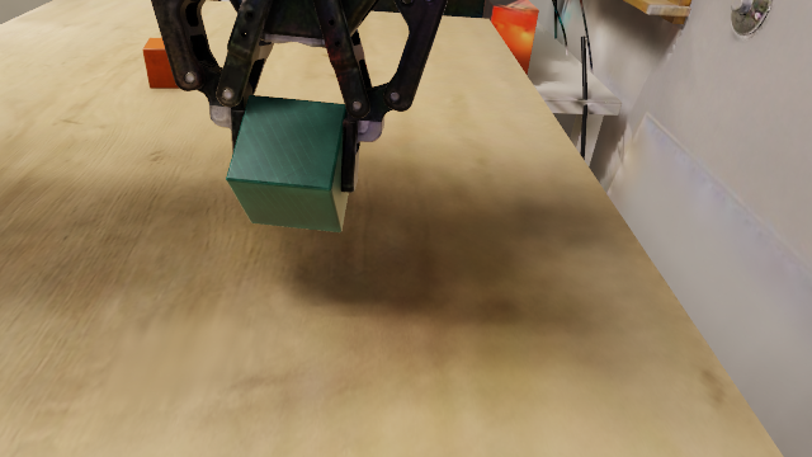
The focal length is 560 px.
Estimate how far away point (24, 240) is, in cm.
34.1
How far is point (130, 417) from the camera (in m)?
0.244
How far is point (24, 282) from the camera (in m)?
0.310
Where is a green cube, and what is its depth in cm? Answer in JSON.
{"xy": [273, 189], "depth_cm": 26.7}
